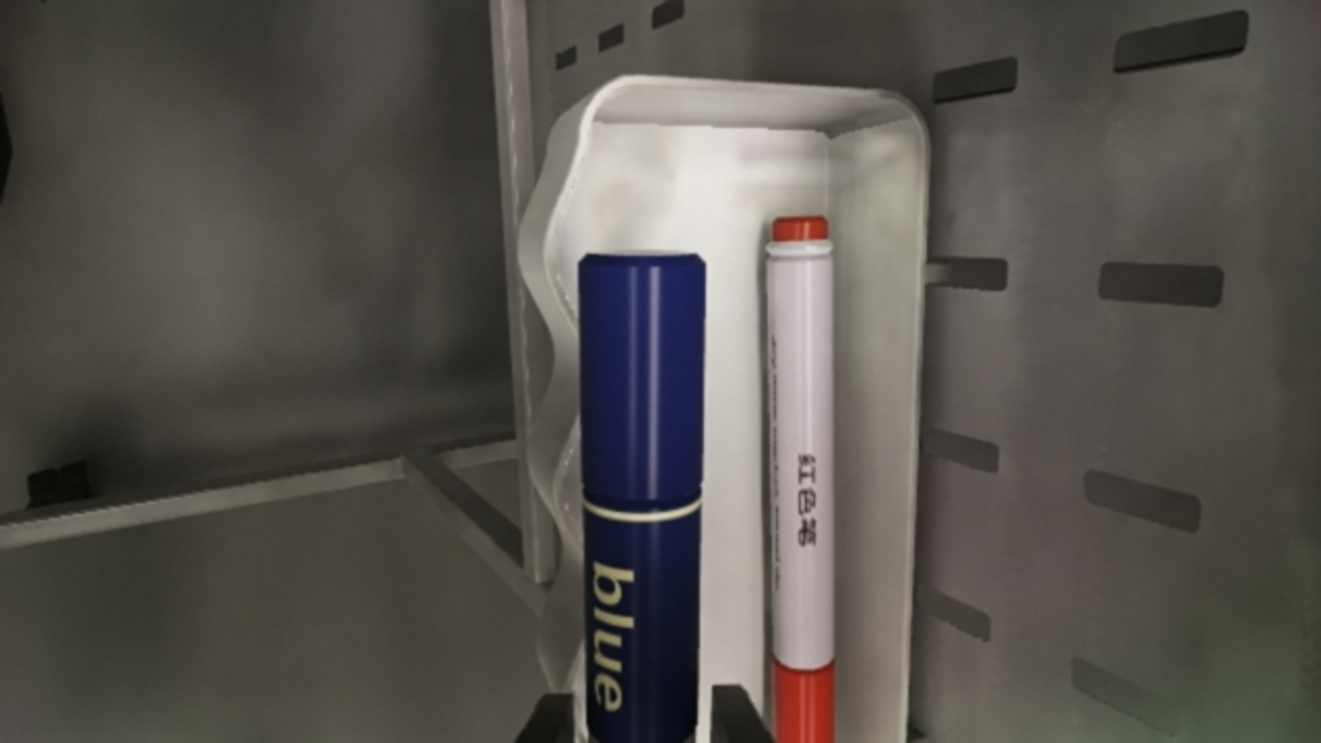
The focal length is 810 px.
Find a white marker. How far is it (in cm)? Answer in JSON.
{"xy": [812, 595], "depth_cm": 19.8}
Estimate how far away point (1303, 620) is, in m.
0.129
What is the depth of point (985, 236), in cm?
17.1
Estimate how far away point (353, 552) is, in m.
0.743
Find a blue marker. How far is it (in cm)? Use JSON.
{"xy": [620, 657], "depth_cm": 10.4}
